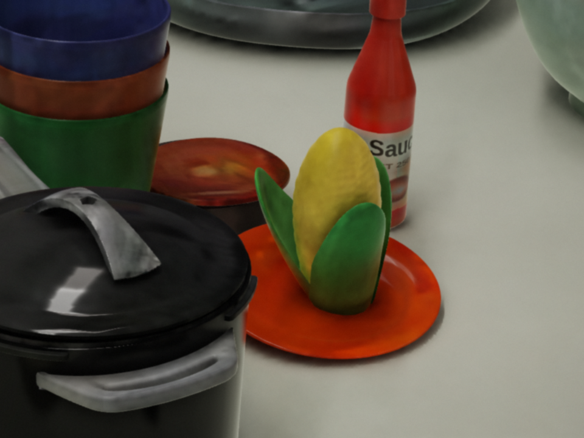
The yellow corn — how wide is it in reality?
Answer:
5.2 cm
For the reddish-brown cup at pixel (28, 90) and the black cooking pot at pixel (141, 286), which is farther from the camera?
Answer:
the reddish-brown cup
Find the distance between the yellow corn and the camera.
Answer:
75.4 cm
